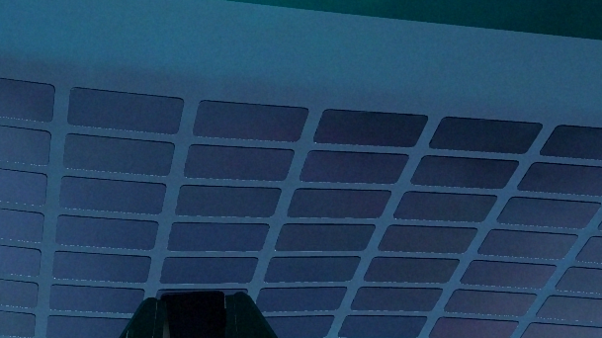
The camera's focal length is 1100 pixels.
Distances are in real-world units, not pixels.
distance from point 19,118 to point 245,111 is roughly 36 millimetres
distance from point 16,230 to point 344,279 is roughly 65 millimetres
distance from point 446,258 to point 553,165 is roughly 32 millimetres
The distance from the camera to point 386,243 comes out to 211 millimetres.
